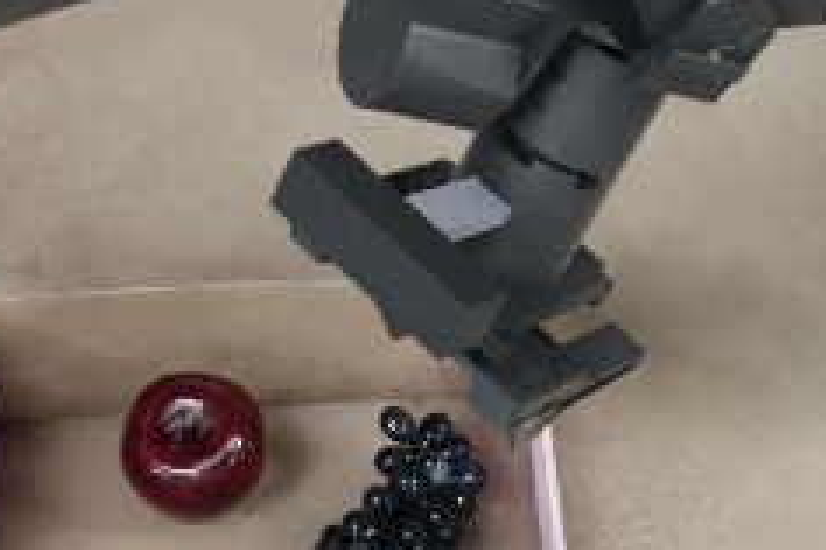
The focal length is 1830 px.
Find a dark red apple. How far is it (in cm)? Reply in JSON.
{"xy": [215, 464], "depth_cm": 92.7}
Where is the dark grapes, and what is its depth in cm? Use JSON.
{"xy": [372, 541], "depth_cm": 93.6}
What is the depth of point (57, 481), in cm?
100.8
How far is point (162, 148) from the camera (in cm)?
112.2
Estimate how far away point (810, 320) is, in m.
1.058
